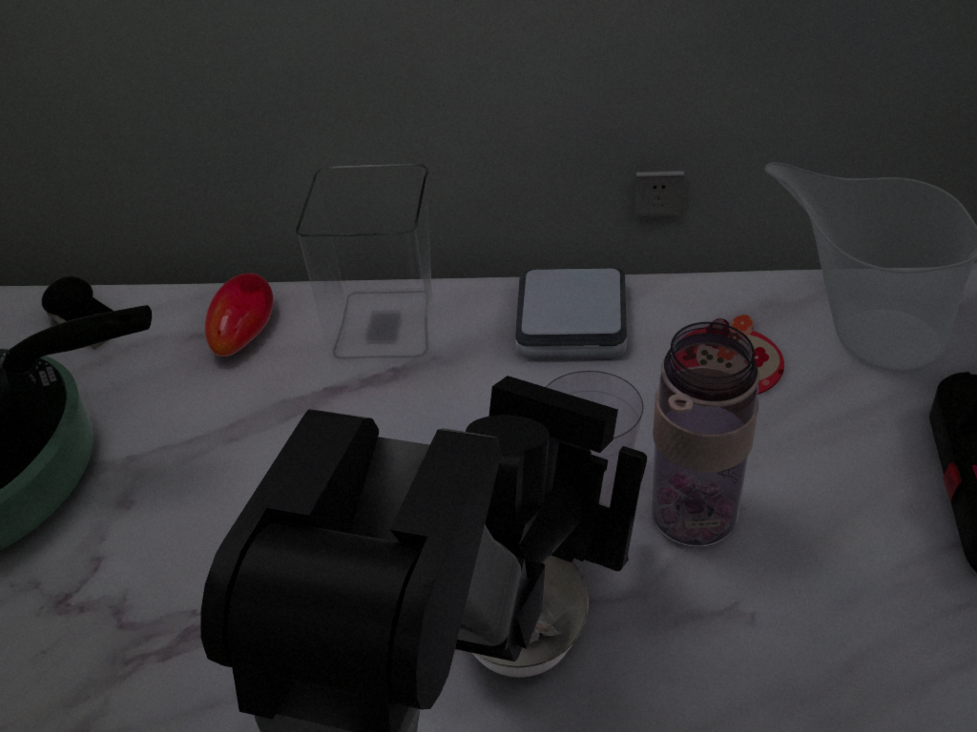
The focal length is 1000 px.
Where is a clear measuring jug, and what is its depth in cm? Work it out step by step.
Position in the image: (873, 248)
Opposite edges: (822, 275), (967, 211)
Size in the image = sqrt((967 - 822)^2 + (275 - 211)^2) = 158 px
True size: about 15.3 cm
Depth = focal length * true size / size in the image = 1000 * 15.3 / 158 = 96.8 cm
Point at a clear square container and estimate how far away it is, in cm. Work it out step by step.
Position in the image: (368, 249)
Opposite edges: (360, 166), (367, 362)
Size in the image = sqrt((367 - 360)^2 + (362 - 166)^2) = 196 px
True size: about 21.3 cm
Depth = focal length * true size / size in the image = 1000 * 21.3 / 196 = 108.7 cm
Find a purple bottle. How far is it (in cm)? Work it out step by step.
Position in the image: (707, 446)
Opposite edges: (652, 430), (753, 437)
Size in the image = sqrt((753 - 652)^2 + (437 - 430)^2) = 101 px
True size: about 8.0 cm
Depth = focal length * true size / size in the image = 1000 * 8.0 / 101 = 79.2 cm
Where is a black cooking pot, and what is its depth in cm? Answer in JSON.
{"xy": [103, 324], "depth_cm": 88.1}
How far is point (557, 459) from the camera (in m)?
0.773
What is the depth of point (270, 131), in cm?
199.5
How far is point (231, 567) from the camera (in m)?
0.392
